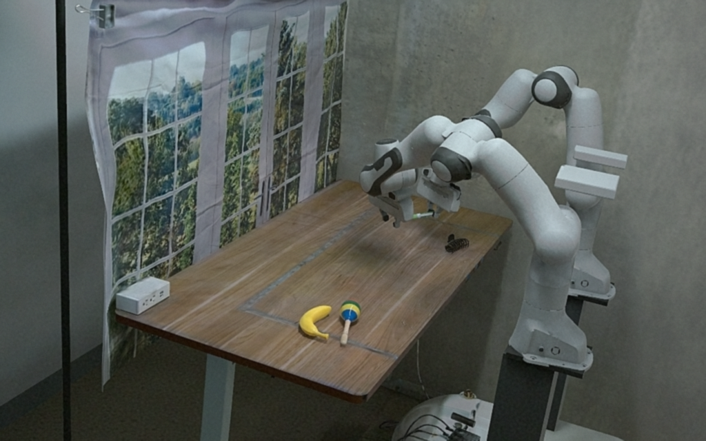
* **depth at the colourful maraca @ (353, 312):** 7 feet
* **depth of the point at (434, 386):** 12 feet
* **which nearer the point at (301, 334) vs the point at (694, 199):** the point at (301, 334)
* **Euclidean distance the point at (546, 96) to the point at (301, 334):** 3 feet
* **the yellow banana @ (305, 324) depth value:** 7 feet
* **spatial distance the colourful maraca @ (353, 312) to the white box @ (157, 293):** 2 feet
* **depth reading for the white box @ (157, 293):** 7 feet
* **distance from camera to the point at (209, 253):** 9 feet
